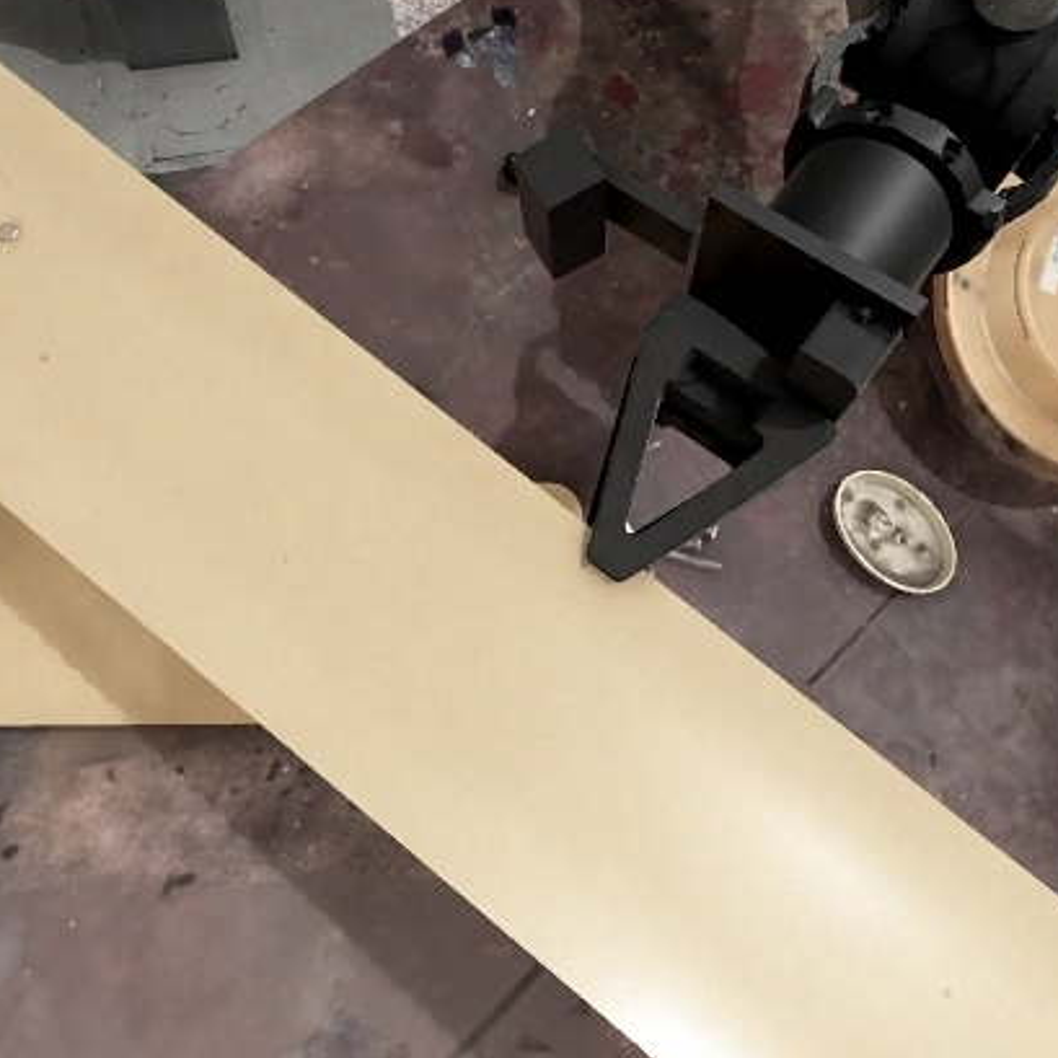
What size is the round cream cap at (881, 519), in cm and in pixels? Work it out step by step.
True size: about 8.8 cm
Endpoints: (843, 481), (946, 584)
Size in pixels = sqrt((946 - 843)^2 + (584 - 481)^2) = 146 px
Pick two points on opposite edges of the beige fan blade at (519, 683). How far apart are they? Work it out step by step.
True size: about 10.4 cm
Endpoints: (391, 835), (610, 578)
Size in pixels = sqrt((610 - 391)^2 + (835 - 578)^2) = 338 px
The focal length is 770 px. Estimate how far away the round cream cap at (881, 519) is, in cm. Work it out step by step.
Depth = focal length * true size / size in pixels = 770 * 8.8 / 146 = 46.4 cm
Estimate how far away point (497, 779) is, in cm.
23.4
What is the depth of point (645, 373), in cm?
24.0
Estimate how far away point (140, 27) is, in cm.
81.8
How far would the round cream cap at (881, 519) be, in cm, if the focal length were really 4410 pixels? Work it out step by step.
Depth = focal length * true size / size in pixels = 4410 * 8.8 / 146 = 265.8 cm
